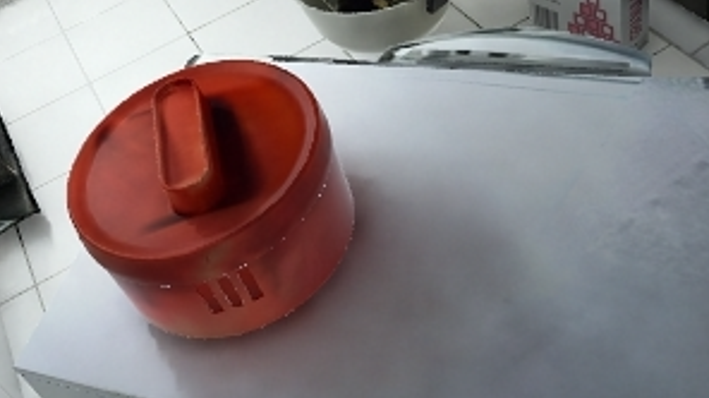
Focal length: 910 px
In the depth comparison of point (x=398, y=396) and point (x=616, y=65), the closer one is point (x=398, y=396).
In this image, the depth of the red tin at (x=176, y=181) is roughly 37.9 cm.
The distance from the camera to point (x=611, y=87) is 45.5 cm.
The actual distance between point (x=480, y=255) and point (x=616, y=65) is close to 13.5 cm.
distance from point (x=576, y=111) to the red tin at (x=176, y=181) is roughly 20.1 cm
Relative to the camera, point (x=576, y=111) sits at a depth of 45.0 cm.
